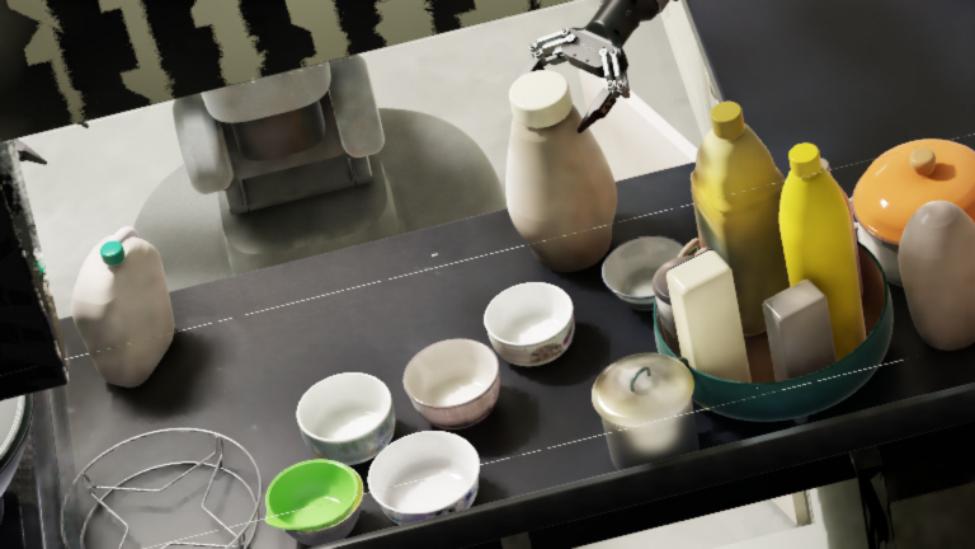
Query: Set the gripper width for the pink patterned bowl near (441, 395): how wide is it?
Result: 0.1m.
Query: Does the white bowl near (523, 311) stretch wider than 0.07m?
A: Yes B: No
Result: A
Query: Say the depth of the lidded cylindrical container near (649, 386).
A: 2.7m B: 1.7m C: 4.2m
Result: C
Query: i need the depth for the bottle near (540, 206)
A: 4.5m B: 2.3m C: 8.7m D: 16.8m
Result: A
